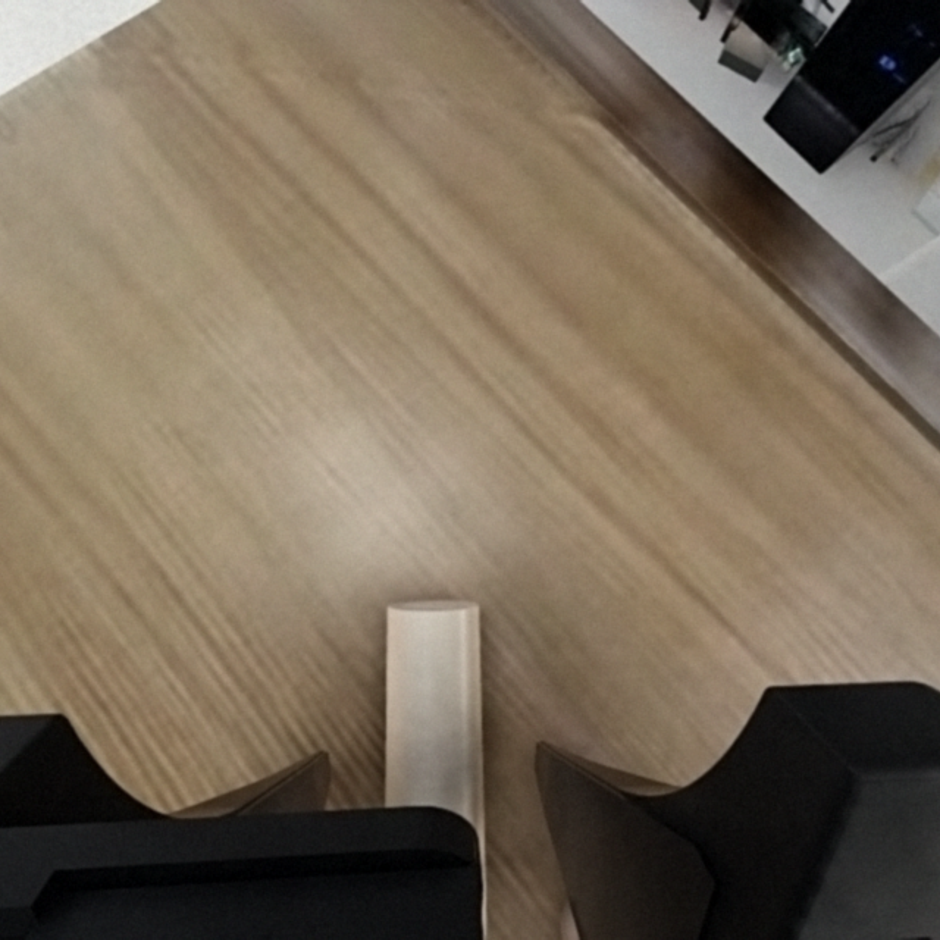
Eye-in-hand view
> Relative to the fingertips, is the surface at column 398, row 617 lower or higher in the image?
higher
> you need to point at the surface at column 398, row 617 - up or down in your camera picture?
up
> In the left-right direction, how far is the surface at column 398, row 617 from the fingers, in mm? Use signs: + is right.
-9
